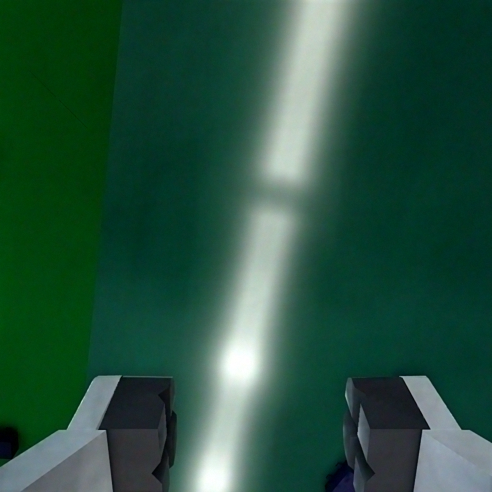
The spot at pixel (84,92) is to the right of the end effector, true? Answer: nope
Can you confirm the jaws are lined up with the spot at pixel (487,304) to within 30mm? Answer: nope
Is the spot at pixel (230,318) still farther away than 50mm along the line the tool tip is pointing? Answer: nope
